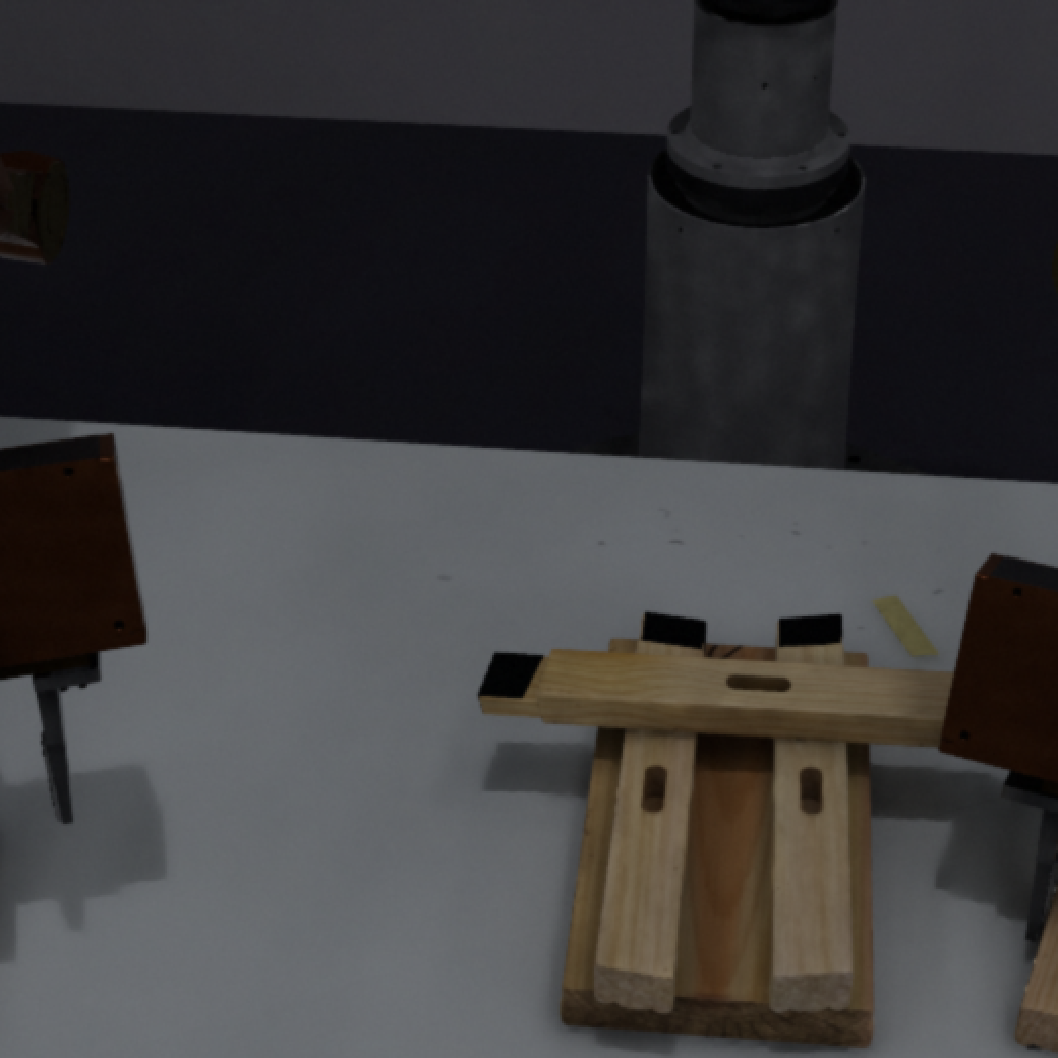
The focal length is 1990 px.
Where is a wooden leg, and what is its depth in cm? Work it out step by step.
Pixel: (633, 938)
Opposite edges: (608, 866), (685, 873)
Apparent span = √((685 - 608)² + (873 - 866)²) = 77 px
True span ≈ 3.4 cm
Depth = focal length · true span / apparent span = 1990 · 3.4 / 77 = 87.9 cm
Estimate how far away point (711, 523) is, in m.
1.15
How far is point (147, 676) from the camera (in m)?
1.05
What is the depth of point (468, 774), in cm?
99.5
